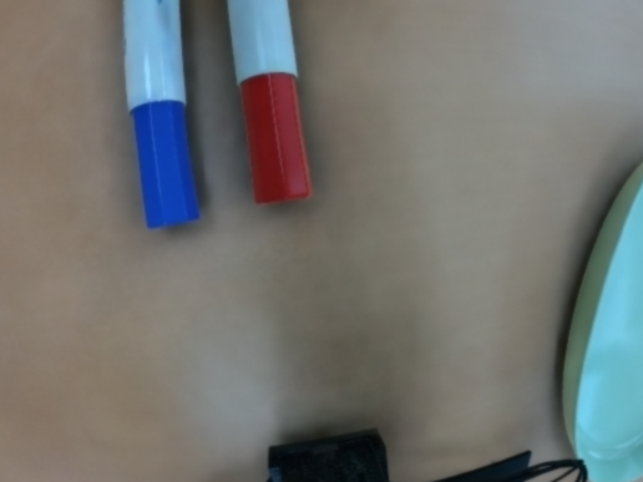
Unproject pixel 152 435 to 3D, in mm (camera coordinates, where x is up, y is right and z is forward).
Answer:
(-71, -61, 112)

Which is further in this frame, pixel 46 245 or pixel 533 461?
pixel 533 461

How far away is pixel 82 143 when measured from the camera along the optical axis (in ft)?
0.33

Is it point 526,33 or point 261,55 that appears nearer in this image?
point 261,55

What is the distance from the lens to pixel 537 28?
0.369ft

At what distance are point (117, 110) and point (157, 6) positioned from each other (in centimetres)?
3.5

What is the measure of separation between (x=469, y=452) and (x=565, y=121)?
0.14m

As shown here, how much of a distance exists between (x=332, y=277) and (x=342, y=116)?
49 millimetres

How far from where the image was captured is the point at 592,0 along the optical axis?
0.375ft

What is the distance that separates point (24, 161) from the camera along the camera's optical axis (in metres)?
0.10

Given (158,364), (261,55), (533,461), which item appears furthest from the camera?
(533,461)

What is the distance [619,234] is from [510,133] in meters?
0.05

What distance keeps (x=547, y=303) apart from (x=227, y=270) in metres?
0.12

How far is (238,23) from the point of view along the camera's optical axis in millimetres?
88

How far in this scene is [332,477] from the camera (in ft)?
0.29

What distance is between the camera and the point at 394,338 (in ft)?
0.39

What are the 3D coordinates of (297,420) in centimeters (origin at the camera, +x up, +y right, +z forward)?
(-6.2, -0.8, 11.7)

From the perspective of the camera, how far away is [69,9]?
9.3 cm

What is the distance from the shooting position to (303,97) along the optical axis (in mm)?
107

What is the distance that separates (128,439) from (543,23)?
0.23 meters

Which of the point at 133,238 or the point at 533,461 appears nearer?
the point at 133,238

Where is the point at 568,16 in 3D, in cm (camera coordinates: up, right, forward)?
(9.7, 10.6, 11.4)

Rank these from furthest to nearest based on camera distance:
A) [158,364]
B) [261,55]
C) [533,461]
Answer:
[533,461], [158,364], [261,55]
